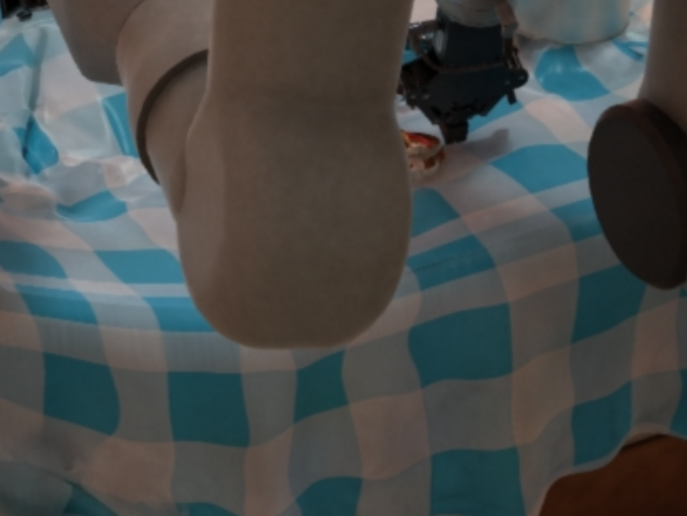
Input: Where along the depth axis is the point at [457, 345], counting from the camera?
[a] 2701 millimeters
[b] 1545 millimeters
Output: [b]
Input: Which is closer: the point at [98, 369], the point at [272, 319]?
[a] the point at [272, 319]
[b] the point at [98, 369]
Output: [a]
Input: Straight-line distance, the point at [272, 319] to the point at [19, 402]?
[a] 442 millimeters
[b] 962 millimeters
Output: [a]
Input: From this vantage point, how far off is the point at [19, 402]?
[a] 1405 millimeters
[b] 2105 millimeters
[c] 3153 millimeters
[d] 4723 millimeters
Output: [a]
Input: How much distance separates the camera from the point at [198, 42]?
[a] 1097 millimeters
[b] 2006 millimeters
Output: [a]
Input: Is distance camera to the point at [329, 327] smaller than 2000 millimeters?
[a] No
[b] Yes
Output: [b]
